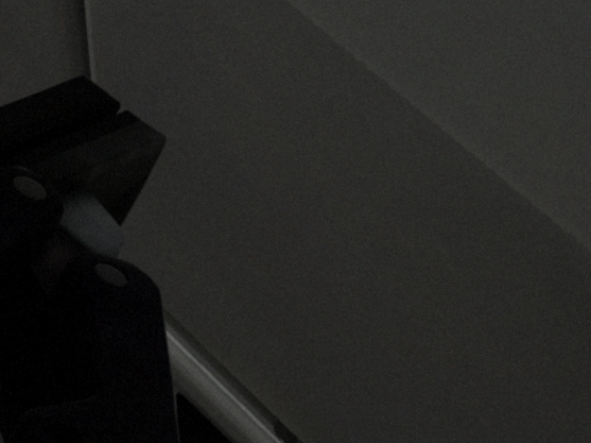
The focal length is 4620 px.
Give me the depth of the spot at pixel (44, 433).
Options: 57.9 cm | 26.4 cm
57.9 cm
Please estimate how far the spot at pixel (129, 142) lies from the spot at pixel (540, 198).
Options: 7.5 cm | 13.5 cm | 4.2 cm
7.5 cm
Please tell me the depth of the spot at pixel (540, 198) as seen from the camera.
Options: 70.4 cm | 142.2 cm | 17.2 cm | 34.8 cm
70.4 cm
I want to know how far the spot at pixel (365, 35) is from the camera.
Options: 38.2 cm | 20.6 cm | 130.6 cm | 70.6 cm
70.6 cm
